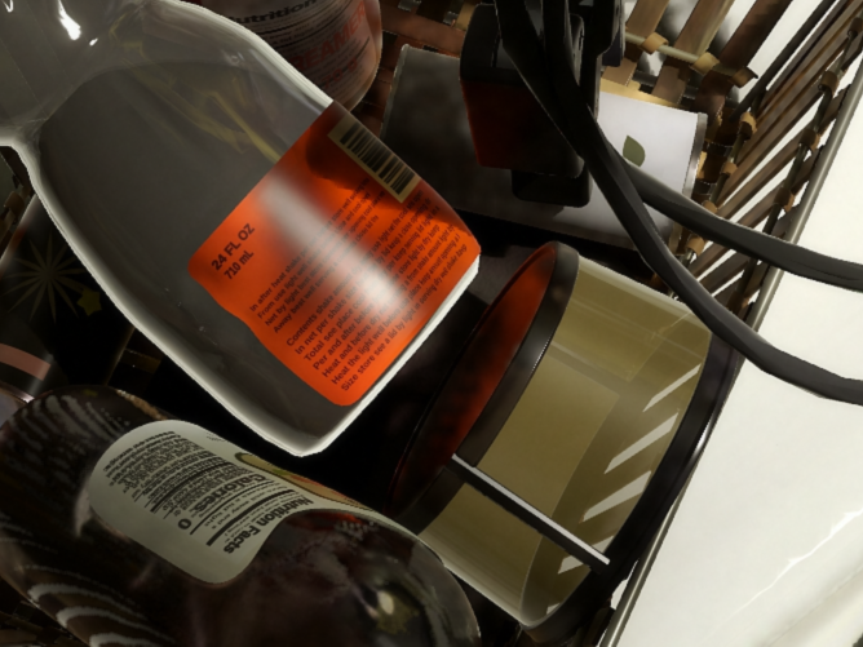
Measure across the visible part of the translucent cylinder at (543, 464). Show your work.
True size: about 8.5 cm
Edges: (469, 584), (652, 289)
Size in pixels = sqrt((652 - 469)^2 + (584 - 289)^2) = 347 px
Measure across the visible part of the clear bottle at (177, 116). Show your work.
True size: about 7.3 cm
Edges: (65, 240), (253, 33)
Size in pixels = sqrt((253 - 65)^2 + (240 - 33)^2) = 280 px
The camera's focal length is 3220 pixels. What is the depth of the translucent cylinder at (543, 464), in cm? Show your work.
Depth = focal length * true size / size in pixels = 3220 * 8.5 / 347 = 78.9 cm
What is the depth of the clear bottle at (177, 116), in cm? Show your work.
Depth = focal length * true size / size in pixels = 3220 * 7.3 / 280 = 84.0 cm
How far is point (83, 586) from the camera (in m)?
0.792
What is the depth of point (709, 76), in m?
0.938
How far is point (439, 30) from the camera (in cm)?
95.2
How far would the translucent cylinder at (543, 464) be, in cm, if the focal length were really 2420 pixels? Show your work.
Depth = focal length * true size / size in pixels = 2420 * 8.5 / 347 = 59.3 cm
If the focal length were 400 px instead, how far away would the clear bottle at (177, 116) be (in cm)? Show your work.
Depth = focal length * true size / size in pixels = 400 * 7.3 / 280 = 10.4 cm
